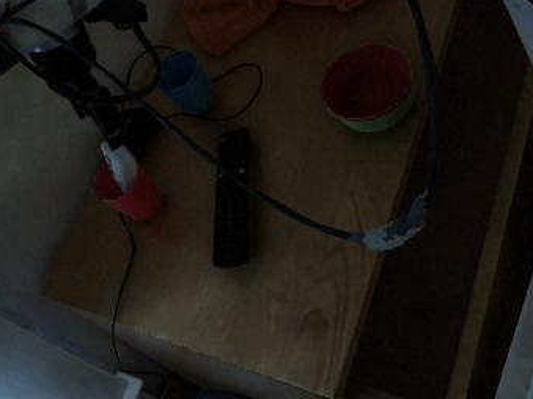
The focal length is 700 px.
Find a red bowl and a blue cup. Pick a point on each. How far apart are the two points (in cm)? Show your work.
Red bowl: at (371, 71), depth ≈ 97.2 cm
Blue cup: at (192, 79), depth ≈ 104.0 cm
Offset across the image ≈ 24.6 cm
Depth offset = 104.0 − 97.2 = 6.8 cm
Straight-line distance = √(offset across the image² + depth offset²) = √(24.6² + 6.8²) = 25.5 cm
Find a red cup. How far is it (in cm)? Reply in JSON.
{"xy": [150, 198], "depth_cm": 101.3}
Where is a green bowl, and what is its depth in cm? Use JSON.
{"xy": [398, 112], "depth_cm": 89.0}
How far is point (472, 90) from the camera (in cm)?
114.3
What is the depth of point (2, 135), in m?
1.012
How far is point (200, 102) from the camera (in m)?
1.080
